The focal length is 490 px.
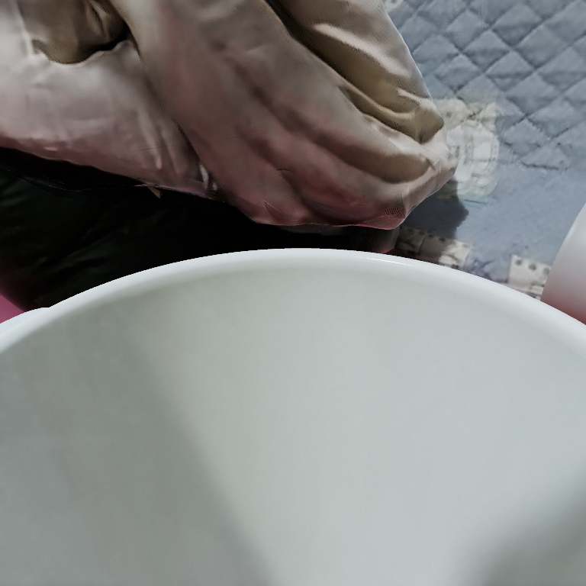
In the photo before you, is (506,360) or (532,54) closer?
(506,360)

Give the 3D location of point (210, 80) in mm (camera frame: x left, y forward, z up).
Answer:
(43, 255, 110)

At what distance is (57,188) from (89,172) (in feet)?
0.06

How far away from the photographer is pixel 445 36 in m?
0.40

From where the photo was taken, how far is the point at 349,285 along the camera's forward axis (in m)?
0.08

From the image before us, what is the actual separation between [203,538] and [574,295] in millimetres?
233

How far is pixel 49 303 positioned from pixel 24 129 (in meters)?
0.10

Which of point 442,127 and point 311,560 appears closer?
point 311,560

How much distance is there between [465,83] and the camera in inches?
15.64

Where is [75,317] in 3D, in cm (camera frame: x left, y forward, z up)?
(3.1, 7.0, -0.3)

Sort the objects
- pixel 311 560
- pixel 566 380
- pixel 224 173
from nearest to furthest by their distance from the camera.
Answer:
pixel 566 380 < pixel 311 560 < pixel 224 173

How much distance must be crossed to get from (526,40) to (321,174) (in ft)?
0.70

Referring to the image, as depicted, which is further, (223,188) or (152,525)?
(223,188)

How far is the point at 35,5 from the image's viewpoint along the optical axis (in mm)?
240

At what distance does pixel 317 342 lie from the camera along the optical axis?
0.09m

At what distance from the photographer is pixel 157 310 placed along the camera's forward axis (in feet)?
0.26

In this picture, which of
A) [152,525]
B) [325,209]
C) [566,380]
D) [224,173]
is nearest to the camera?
[566,380]

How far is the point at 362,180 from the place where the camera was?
0.946 ft

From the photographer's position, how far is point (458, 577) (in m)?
0.09

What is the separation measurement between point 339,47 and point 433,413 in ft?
0.83

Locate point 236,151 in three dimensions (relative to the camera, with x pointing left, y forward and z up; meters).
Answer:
(0.030, 0.267, 0.076)

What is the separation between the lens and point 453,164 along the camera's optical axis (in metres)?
0.33

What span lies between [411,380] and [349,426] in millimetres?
18
